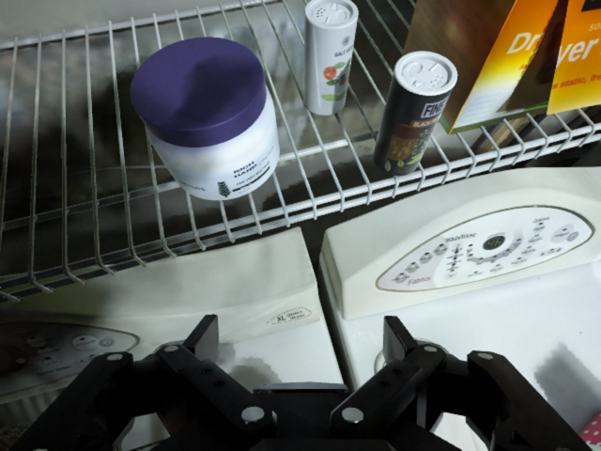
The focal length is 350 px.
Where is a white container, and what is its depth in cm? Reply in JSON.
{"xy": [319, 86], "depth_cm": 30.5}
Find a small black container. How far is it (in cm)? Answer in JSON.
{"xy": [410, 120], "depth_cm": 24.4}
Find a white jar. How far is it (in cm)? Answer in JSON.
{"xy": [203, 167], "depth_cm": 24.8}
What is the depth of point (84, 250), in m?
0.847
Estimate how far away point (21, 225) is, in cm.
29.1
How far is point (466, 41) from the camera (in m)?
0.268
